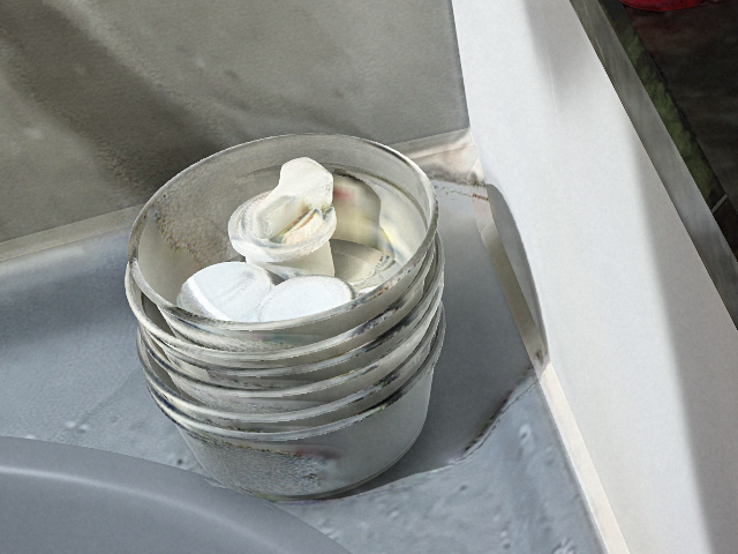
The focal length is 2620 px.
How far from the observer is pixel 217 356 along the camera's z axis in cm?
86.1

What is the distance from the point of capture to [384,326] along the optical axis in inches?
34.31

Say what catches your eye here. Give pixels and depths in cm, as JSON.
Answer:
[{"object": "ribbed round container", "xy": [349, 362], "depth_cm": 86.9}]

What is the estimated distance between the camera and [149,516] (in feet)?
3.074

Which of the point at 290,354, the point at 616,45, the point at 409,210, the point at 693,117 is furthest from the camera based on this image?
the point at 409,210

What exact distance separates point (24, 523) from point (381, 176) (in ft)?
0.612

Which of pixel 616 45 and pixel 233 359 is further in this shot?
pixel 233 359

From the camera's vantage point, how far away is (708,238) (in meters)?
0.599

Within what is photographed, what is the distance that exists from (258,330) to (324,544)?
8.8cm

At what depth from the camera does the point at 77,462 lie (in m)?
0.953

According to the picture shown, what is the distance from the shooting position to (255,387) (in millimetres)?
873

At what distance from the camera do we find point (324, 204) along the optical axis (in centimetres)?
91.3

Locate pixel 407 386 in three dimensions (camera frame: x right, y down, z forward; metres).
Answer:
(0.013, 0.037, 0.887)

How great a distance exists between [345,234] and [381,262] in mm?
20

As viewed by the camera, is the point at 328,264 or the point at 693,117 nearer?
the point at 693,117

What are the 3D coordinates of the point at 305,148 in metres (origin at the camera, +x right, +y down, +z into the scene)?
(-0.023, -0.046, 0.936)

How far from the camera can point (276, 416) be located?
0.872 metres

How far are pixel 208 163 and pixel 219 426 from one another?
0.101 meters
